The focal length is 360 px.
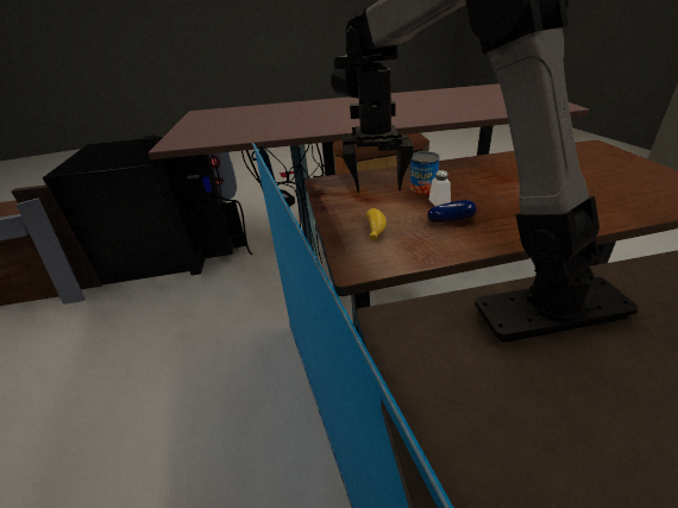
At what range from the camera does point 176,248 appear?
184.2 cm

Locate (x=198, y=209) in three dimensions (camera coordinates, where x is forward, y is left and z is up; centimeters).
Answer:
(182.9, 70.0, 23.1)

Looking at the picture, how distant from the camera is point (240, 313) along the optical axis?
1.651 meters

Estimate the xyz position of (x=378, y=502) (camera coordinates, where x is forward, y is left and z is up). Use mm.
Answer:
(609, -67, -396)

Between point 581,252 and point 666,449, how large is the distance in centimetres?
21.7

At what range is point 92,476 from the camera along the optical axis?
114.7 cm

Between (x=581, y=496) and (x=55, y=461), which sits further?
(x=55, y=461)

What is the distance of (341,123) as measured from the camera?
139.4 centimetres

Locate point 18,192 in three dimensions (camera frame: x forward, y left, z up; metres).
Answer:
(1.560, 1.343, 0.270)

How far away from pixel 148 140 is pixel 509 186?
4.571 feet

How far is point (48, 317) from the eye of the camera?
1737 mm

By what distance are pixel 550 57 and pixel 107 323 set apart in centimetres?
187.9

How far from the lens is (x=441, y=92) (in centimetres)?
173.1

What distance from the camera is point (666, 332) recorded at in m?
0.455

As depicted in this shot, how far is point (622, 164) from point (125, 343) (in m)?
1.854

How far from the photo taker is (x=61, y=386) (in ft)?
4.656

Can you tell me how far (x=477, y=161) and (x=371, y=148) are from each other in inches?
42.79

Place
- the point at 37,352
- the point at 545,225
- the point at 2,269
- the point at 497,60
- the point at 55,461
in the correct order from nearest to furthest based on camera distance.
the point at 497,60
the point at 545,225
the point at 55,461
the point at 37,352
the point at 2,269

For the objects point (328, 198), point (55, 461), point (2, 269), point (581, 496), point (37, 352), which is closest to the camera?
point (581, 496)

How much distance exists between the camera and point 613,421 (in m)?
0.374

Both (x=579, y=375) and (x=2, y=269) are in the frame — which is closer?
(x=579, y=375)

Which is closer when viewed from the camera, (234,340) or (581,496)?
(581,496)

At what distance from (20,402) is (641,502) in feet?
5.823
